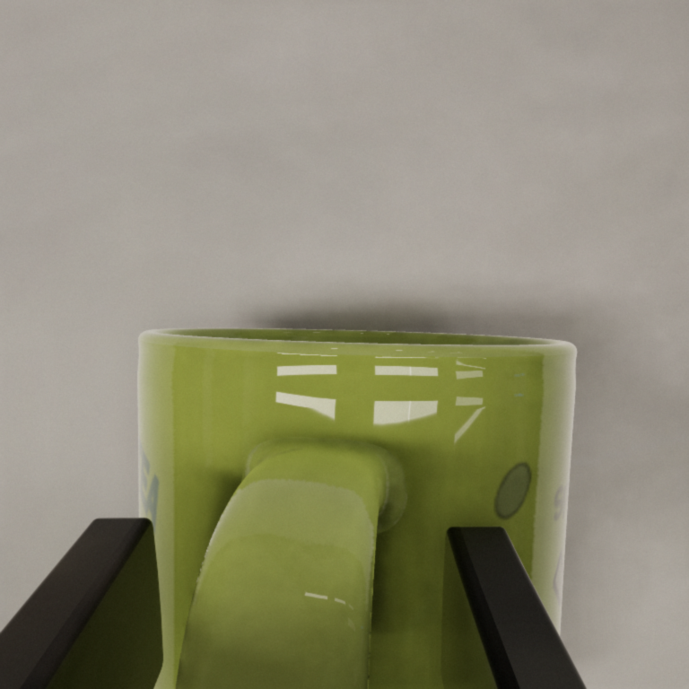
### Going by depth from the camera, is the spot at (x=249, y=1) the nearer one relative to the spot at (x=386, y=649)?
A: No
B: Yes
A

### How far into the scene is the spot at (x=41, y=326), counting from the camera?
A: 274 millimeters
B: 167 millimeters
B

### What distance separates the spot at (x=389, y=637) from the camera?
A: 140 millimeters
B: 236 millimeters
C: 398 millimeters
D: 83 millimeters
D

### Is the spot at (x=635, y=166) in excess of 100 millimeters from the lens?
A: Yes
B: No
A

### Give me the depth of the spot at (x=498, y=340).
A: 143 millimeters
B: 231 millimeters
A

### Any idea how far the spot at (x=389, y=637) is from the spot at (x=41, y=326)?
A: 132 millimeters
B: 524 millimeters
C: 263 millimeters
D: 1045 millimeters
A

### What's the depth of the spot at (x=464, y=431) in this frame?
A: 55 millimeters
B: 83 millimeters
B

